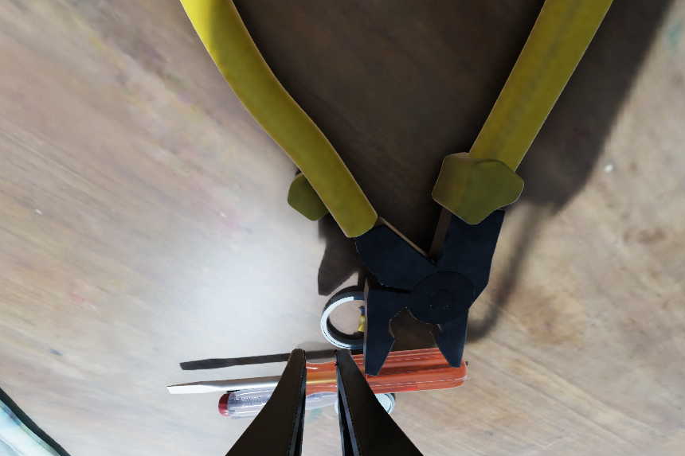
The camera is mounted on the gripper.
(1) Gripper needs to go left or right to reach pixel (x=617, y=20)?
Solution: Right.
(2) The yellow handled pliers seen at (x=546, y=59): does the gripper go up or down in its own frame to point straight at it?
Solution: Up.
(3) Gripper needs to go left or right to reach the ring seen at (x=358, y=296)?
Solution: Right.
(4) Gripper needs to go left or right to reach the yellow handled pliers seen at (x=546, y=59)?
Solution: Right.
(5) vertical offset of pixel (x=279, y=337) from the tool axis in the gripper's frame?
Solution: Down by 1.6 centimetres.
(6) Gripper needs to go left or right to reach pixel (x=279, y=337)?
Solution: Left.
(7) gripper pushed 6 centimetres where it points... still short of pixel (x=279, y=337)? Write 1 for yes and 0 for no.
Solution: 0
